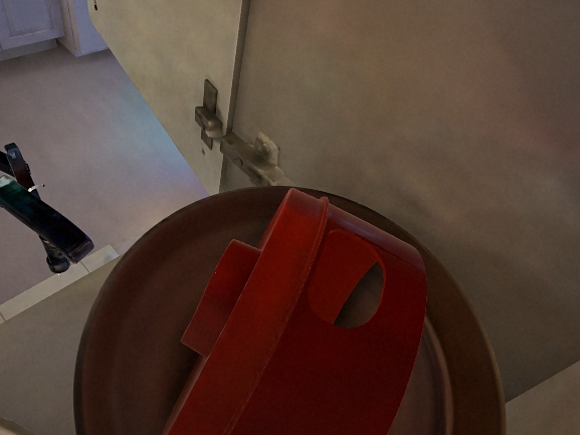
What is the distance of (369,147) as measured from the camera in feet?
0.892

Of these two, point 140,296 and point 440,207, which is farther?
point 440,207

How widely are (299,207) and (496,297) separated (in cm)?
16.0

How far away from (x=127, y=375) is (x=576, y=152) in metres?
0.224

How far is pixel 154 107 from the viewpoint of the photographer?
498 millimetres

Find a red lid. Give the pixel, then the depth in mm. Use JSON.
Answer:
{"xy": [283, 375], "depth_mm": 136}

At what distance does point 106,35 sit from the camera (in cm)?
56.3

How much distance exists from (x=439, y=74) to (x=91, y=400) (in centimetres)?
21.3

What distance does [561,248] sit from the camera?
21.8 cm

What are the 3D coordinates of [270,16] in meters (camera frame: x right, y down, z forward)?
(-0.012, -0.130, 0.276)

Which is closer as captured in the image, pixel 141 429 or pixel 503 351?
pixel 141 429

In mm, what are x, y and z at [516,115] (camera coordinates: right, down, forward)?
(106, -48, 202)

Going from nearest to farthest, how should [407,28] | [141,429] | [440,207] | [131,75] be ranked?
[141,429]
[407,28]
[440,207]
[131,75]

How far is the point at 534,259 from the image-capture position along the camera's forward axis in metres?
0.231

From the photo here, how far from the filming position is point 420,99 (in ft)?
0.760

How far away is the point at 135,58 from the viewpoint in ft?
1.630

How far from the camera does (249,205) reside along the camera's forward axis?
251 mm

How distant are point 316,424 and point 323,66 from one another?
0.667 feet
